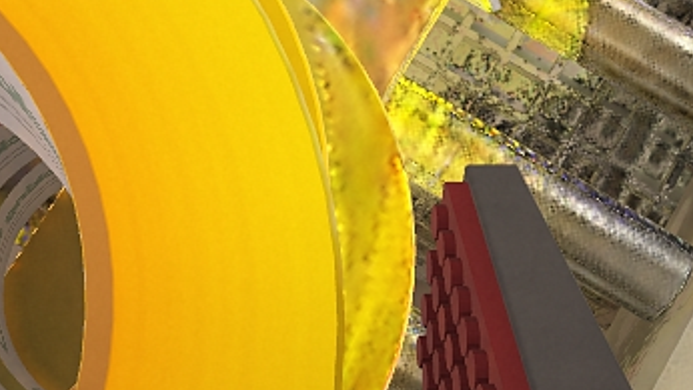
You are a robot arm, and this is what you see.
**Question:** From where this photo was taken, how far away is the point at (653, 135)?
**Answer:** 908 mm

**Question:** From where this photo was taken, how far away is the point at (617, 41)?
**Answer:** 502 mm

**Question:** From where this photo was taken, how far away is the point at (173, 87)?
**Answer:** 122 mm

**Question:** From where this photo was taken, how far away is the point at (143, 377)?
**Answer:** 117 mm

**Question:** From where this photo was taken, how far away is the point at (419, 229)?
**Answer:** 1034 mm

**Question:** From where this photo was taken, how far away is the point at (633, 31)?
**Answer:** 501 mm

